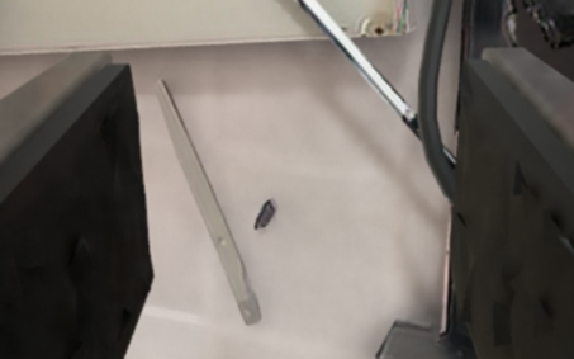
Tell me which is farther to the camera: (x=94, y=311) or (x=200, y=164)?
(x=200, y=164)

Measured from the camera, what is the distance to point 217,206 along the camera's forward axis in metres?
0.177

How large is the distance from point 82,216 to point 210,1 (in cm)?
9.9

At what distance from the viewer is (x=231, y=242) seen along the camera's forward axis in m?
0.178

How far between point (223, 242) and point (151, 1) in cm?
5.5

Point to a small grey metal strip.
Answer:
[202,189]

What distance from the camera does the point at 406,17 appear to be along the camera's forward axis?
140mm

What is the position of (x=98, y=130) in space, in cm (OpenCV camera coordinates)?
(-1.5, -0.4, 6.4)

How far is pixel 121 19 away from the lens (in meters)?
0.160

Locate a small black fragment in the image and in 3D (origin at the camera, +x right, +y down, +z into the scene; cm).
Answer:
[271, 209], at (-0.3, 0.7, 17.2)

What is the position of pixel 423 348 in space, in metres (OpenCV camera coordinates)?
(0.027, 0.033, 0.156)

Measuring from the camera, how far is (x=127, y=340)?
73 millimetres

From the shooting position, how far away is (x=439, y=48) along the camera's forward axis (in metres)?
0.120

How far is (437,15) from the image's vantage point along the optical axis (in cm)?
12.0

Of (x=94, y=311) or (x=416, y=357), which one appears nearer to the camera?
(x=94, y=311)

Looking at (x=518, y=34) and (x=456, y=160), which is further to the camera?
(x=518, y=34)

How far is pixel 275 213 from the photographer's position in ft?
0.568

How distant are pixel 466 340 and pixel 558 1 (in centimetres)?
6.7
